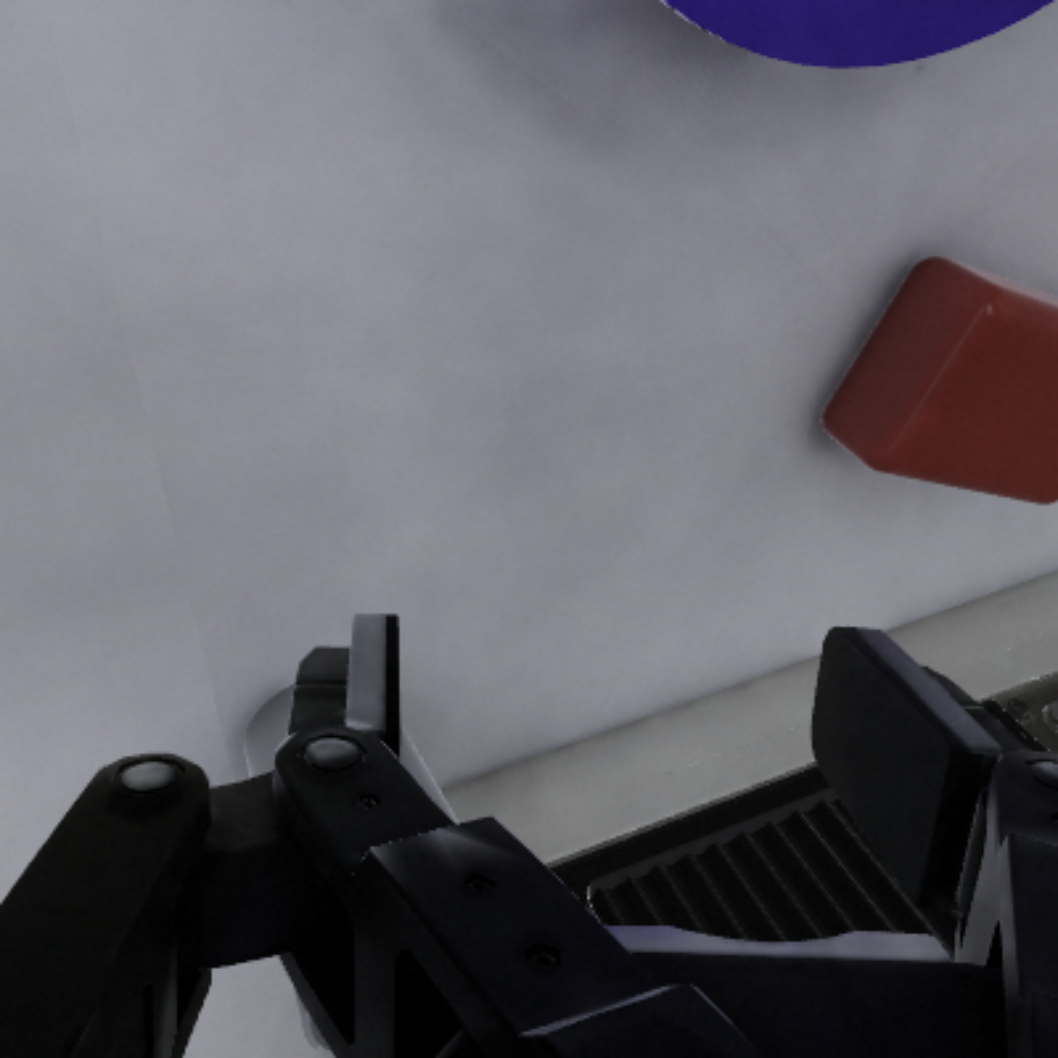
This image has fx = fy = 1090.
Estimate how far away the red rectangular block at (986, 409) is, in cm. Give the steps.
True span ≈ 6.7 cm
Opposite edges: (958, 488), (1029, 288)
Apparent span = √((1029 - 958)² + (488 - 288)²) = 212 px
Depth = focal length · true span / apparent span = 1090 · 6.7 / 212 = 34.4 cm
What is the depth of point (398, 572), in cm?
34.8
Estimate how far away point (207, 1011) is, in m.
0.457
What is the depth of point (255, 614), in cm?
33.8
